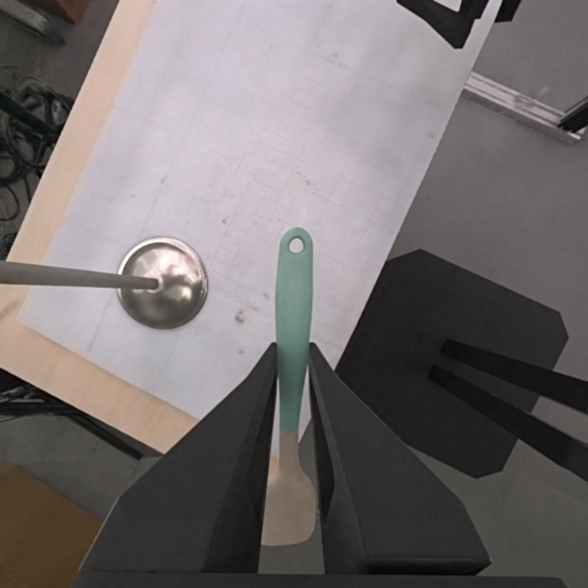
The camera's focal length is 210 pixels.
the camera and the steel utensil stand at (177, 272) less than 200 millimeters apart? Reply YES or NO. NO
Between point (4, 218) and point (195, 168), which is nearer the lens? point (195, 168)
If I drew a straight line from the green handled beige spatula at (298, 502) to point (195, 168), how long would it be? 424 millimeters
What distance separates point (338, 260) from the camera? 328 millimeters
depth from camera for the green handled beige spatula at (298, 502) 131 millimeters
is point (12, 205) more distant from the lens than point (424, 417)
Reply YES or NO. YES
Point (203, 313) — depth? 334 millimeters
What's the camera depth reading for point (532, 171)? 909 millimeters
